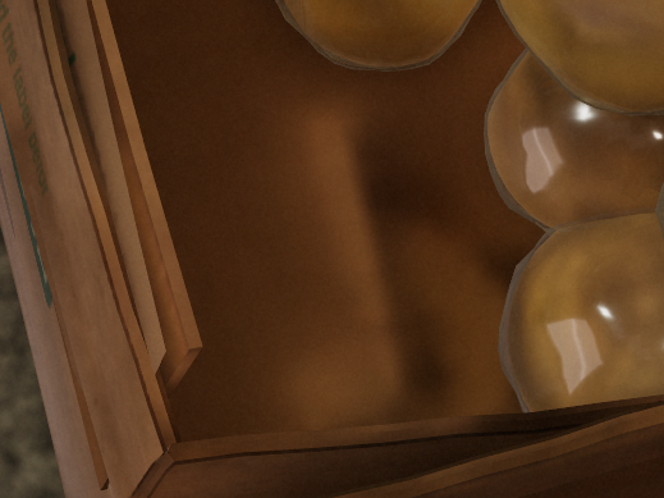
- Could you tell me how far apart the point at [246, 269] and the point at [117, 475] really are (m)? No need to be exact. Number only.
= 0.2
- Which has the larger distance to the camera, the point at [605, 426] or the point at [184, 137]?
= point at [184, 137]
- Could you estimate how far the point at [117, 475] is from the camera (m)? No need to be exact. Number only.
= 1.3
